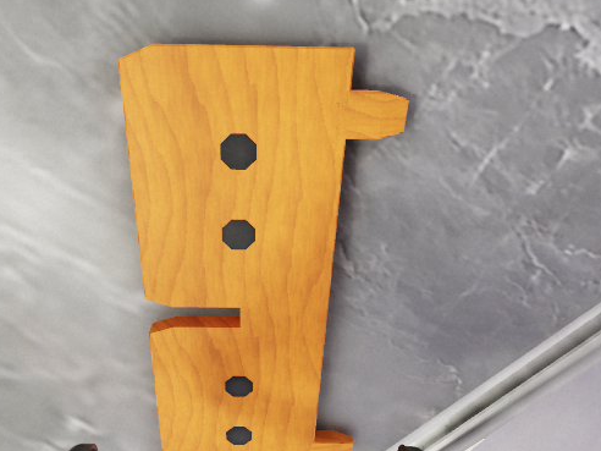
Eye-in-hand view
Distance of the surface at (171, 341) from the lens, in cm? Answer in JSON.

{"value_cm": 10.8}

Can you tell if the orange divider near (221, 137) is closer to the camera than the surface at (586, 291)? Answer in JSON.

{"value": true}

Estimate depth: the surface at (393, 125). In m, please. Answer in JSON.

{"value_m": 0.093}

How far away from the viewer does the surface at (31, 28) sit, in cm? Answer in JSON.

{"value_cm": 8.1}

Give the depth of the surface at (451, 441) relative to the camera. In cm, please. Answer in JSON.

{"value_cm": 16.3}

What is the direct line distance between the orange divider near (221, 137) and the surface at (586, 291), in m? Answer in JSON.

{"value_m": 0.107}

